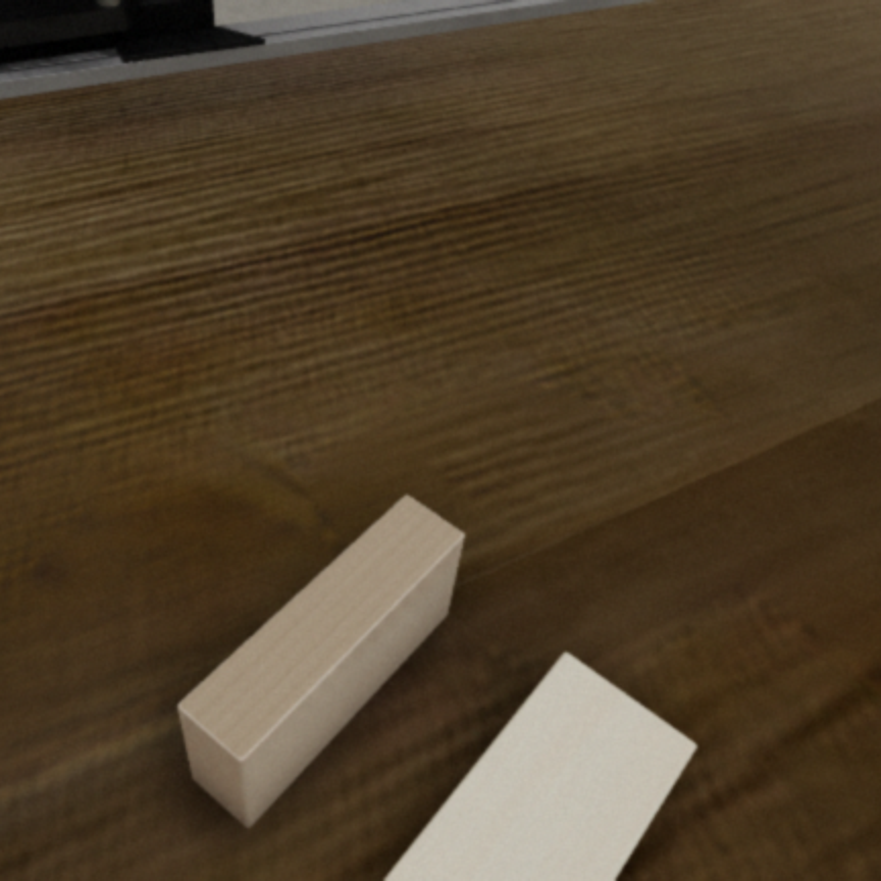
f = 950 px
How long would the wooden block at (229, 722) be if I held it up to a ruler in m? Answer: 0.065 meters.
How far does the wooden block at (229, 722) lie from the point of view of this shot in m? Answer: 0.154 meters.
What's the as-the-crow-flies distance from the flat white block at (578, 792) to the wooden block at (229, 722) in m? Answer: 0.062 meters.
